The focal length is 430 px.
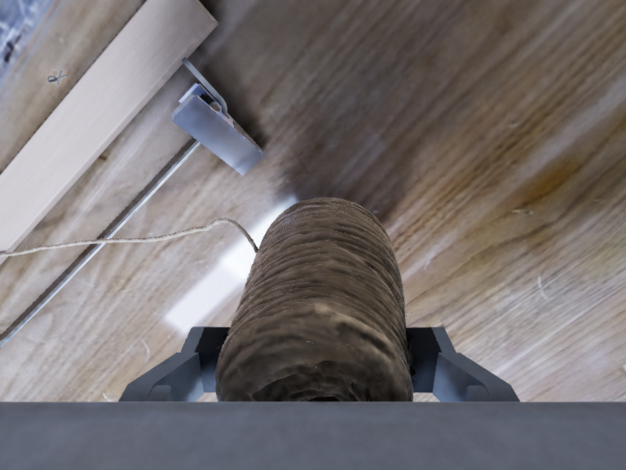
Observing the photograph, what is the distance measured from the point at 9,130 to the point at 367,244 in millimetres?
213

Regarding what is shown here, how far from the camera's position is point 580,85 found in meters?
0.232

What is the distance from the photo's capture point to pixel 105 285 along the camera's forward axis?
0.924 ft

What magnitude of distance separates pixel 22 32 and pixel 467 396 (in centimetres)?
26.4

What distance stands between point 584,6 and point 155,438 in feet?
0.868

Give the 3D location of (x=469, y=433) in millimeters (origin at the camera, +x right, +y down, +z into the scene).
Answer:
(38, 48, 104)

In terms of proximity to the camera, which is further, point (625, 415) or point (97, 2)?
point (97, 2)

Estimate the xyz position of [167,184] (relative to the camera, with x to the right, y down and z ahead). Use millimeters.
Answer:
(-86, -30, 254)

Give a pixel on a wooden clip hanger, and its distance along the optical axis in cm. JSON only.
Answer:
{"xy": [142, 71], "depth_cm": 21.5}

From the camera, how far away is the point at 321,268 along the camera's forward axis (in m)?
0.151

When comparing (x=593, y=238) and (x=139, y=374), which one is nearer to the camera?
(x=593, y=238)

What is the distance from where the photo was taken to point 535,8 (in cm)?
21.7

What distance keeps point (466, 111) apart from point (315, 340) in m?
0.173

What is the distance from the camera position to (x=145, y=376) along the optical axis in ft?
0.437

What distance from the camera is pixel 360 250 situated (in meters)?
0.169

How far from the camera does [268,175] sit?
25.2 cm

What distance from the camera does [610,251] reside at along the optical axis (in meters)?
0.272

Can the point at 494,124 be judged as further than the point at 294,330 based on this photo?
Yes
